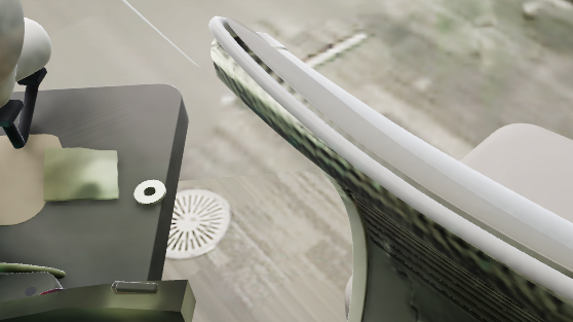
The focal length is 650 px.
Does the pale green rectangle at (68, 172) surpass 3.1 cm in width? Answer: yes
